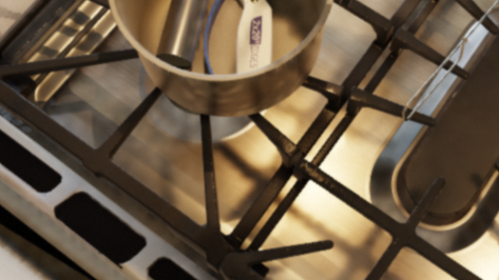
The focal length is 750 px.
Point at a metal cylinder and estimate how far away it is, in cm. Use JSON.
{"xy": [186, 16], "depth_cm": 63.4}
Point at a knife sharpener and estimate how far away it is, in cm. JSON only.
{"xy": [257, 8], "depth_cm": 65.8}
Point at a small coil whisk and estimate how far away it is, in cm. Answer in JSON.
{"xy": [415, 97], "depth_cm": 62.1}
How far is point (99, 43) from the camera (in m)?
0.736
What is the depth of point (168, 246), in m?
0.588
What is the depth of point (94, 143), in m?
0.704
